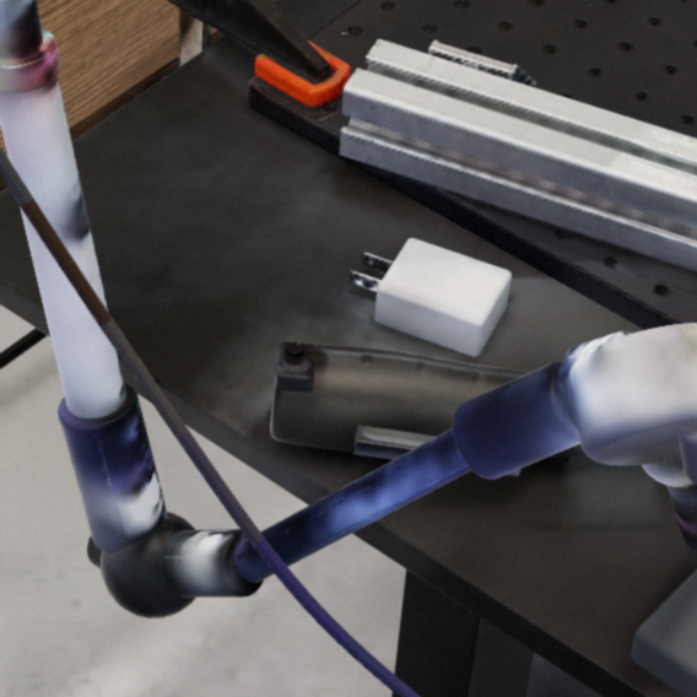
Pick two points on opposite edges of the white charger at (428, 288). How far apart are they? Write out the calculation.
Actual size ≈ 4.0 cm
Edge pixels: (412, 336), (442, 247)
Size in pixels = √((442 - 412)² + (336 - 247)²) = 94 px
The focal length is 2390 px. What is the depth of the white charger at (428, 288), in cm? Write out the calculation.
Depth = focal length × actual size / size in pixels = 2390 × 4.0 / 94 = 101.7 cm
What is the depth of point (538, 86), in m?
1.092
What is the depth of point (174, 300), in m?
0.999
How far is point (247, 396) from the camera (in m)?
0.963
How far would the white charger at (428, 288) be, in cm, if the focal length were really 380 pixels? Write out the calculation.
Depth = focal length × actual size / size in pixels = 380 × 4.0 / 94 = 16.2 cm
